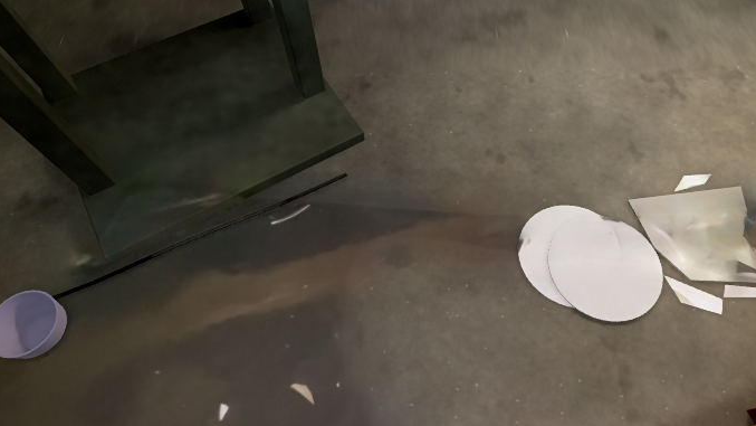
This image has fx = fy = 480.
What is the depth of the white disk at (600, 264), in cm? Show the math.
True span ~ 20.2 cm
Endpoints: (562, 226), (646, 310)
Apparent span = sqrt((646 - 562)**2 + (310 - 226)**2) = 119 px
Distance = focal length * true span / apparent span = 480 * 20.2 / 119 = 81.5 cm
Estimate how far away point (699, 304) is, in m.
0.836
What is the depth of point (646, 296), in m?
0.836
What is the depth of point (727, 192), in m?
0.938
